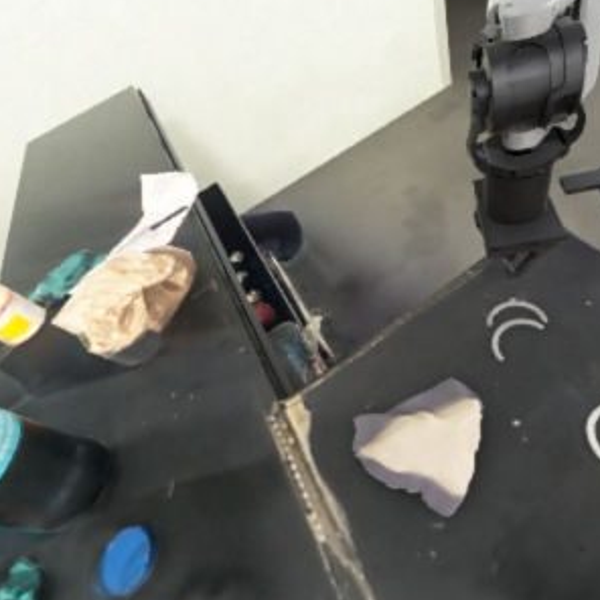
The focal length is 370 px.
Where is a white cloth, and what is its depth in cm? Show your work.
Location: (446, 428)
Edge pixels: (393, 488), (451, 379)
Span in the image = sqrt((451 - 393)^2 + (488 - 379)^2) = 123 px
Real span ≈ 13.9 cm
Depth = focal length * real span / span in the image = 370 * 13.9 / 123 = 41.8 cm
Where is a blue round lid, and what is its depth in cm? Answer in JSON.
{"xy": [124, 550], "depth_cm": 42.3}
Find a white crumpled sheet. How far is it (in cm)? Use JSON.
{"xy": [157, 201], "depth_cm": 92.4}
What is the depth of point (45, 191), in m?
1.208
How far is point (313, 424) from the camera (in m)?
0.463
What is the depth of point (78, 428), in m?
0.572
